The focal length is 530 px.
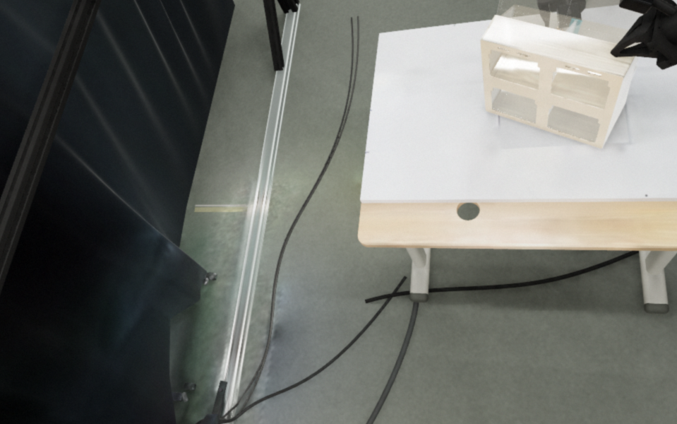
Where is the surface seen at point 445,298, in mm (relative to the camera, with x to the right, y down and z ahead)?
(359, 292, 1790)

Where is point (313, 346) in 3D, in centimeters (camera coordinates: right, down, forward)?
(-8.7, 47.1, 185.5)

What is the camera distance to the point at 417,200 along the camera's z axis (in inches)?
47.71

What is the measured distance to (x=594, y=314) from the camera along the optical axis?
5.383 feet

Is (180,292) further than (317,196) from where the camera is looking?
No

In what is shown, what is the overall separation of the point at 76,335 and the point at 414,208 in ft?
3.342

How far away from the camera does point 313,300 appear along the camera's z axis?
1922mm

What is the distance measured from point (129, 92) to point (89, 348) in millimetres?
815

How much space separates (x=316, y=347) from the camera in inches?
72.88

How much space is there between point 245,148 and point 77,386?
1.170m

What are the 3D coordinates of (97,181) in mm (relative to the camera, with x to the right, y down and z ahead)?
(-700, -87, 1529)

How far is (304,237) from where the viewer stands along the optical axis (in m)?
2.034

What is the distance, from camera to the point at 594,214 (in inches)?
43.33

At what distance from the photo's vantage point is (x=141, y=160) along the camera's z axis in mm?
1886

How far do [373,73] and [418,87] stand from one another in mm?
962

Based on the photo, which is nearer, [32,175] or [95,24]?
[32,175]

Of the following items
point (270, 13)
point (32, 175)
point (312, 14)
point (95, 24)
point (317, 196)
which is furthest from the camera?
point (312, 14)

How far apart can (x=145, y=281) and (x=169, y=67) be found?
84.1cm

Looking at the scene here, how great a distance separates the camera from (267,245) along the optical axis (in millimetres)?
2068

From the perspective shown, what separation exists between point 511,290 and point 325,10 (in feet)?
5.027

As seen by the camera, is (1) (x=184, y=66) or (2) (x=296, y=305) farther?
(1) (x=184, y=66)

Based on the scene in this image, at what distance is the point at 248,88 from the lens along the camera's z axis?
241.8cm

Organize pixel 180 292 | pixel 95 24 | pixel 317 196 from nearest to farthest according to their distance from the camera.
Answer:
pixel 95 24, pixel 180 292, pixel 317 196
